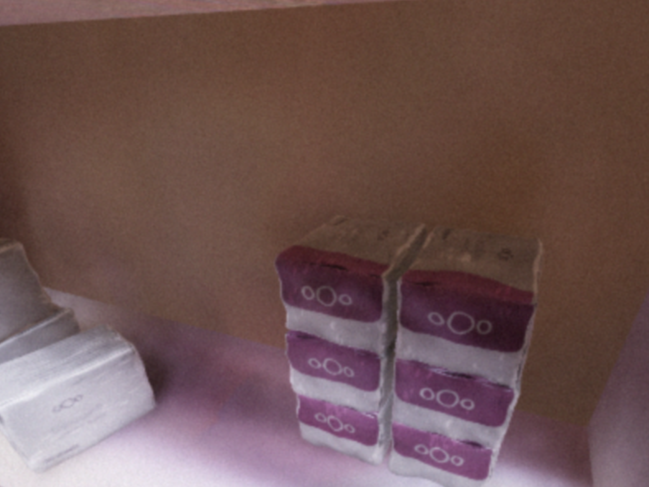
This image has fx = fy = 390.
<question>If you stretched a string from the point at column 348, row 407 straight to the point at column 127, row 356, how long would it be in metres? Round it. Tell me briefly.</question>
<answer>Around 0.19 m, point to point.</answer>
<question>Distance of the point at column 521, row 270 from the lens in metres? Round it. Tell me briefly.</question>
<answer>Somewhere near 0.22 m.</answer>
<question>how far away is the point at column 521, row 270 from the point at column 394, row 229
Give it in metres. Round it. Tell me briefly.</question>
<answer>Estimated: 0.10 m.</answer>
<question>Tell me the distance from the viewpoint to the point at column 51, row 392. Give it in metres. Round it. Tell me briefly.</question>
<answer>About 0.30 m.</answer>
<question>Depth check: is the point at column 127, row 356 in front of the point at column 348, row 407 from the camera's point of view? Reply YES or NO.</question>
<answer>NO</answer>
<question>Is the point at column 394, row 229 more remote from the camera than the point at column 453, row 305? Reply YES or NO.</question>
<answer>YES</answer>
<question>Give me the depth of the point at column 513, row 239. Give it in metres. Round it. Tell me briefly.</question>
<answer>Around 0.26 m.</answer>
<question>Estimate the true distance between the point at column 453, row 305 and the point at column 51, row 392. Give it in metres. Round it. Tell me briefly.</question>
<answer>Somewhere around 0.30 m.</answer>
